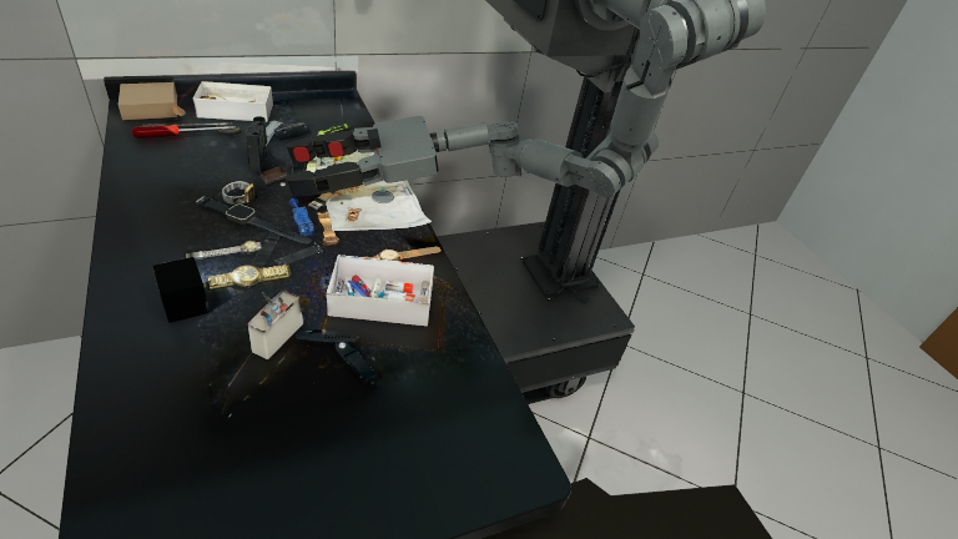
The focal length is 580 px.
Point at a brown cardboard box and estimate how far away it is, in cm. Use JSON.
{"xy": [155, 99], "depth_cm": 135.7}
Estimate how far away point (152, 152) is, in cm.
126.0
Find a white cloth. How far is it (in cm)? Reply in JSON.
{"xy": [406, 216], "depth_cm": 121.0}
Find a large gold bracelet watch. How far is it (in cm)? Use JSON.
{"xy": [250, 272], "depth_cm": 101.1}
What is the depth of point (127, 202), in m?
1.124
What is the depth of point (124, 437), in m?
0.766
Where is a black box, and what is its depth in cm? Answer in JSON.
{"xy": [174, 280], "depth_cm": 90.1}
